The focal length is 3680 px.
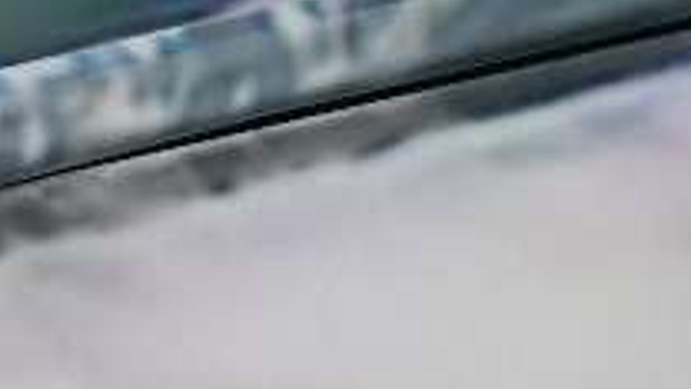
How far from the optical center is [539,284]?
422 millimetres

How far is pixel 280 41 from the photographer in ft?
1.467

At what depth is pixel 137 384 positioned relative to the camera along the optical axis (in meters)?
0.405

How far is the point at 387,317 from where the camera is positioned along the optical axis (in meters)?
0.416

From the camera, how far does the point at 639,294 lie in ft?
1.379

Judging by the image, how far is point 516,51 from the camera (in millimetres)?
462

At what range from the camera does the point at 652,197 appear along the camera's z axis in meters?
0.437

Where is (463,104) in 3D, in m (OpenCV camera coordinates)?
(0.015, -0.011, 0.454)

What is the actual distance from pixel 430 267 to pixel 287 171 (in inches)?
1.03

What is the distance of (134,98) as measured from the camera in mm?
439

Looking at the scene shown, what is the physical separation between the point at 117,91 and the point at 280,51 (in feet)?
0.072

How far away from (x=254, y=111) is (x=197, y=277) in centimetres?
3.3

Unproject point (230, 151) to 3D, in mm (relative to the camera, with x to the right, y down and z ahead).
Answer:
(-14, -5, 445)

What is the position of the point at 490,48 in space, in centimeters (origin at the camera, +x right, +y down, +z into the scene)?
(1.8, -1.8, 45.8)

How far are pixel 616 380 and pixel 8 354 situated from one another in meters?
0.068

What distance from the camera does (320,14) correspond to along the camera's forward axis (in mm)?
450

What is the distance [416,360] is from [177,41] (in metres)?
0.058
